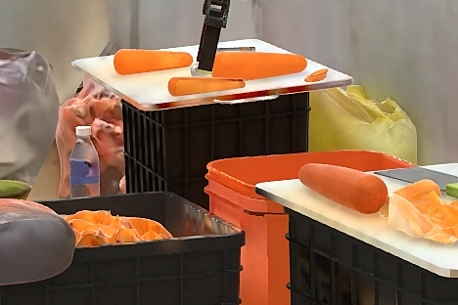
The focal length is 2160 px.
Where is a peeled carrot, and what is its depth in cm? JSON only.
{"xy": [367, 196], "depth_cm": 289.6}
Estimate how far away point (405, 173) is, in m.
3.161
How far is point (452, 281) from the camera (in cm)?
271.9
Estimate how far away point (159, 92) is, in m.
3.526
